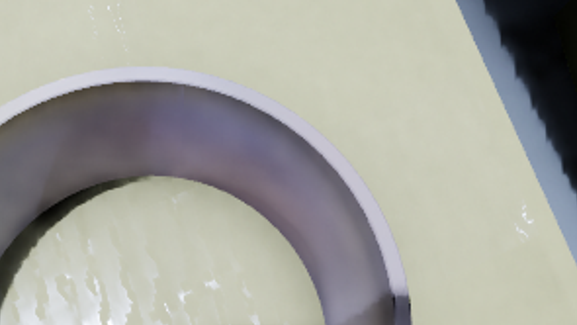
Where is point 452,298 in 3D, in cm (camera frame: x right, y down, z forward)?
(3.6, 3.0, 16.4)

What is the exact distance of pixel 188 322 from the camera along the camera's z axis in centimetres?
15.2

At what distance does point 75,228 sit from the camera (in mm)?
156

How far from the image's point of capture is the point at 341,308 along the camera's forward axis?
0.466 ft

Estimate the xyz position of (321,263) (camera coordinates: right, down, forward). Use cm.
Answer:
(0.6, 2.1, 14.8)

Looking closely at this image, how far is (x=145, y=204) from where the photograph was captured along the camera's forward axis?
16.0 centimetres

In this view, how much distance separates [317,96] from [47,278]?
0.253 feet

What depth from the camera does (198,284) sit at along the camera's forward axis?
0.511ft

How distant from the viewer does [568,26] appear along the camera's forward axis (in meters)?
1.221

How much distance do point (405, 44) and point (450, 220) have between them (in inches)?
1.83

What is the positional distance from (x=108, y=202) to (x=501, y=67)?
1.128 m

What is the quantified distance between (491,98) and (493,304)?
2.01 inches

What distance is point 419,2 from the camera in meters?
0.191

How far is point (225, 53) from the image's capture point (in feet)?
0.582

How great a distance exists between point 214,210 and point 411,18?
2.86 inches

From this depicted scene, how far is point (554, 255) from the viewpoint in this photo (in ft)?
0.564

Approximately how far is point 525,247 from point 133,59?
10.2 cm

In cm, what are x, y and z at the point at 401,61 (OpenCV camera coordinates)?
(2.8, -2.5, 18.4)
